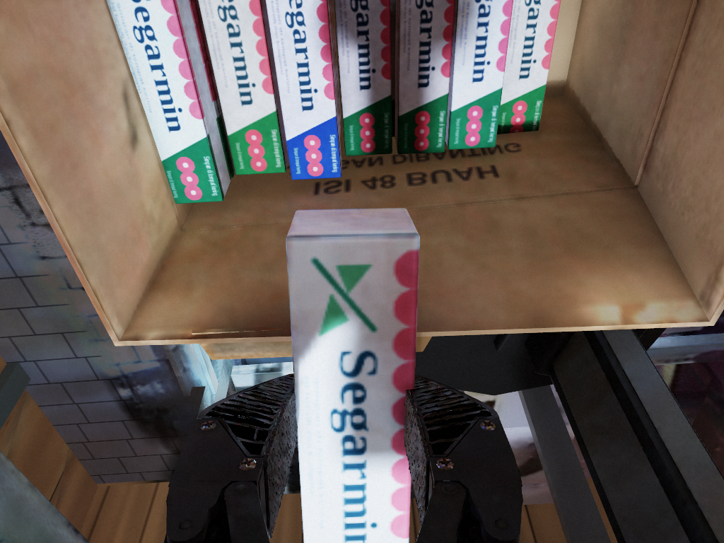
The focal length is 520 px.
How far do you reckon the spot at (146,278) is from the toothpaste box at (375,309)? about 9.8 inches
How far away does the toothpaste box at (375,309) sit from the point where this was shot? about 6.9 inches
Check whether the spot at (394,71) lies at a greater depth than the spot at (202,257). yes
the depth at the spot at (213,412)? about 6.6 inches
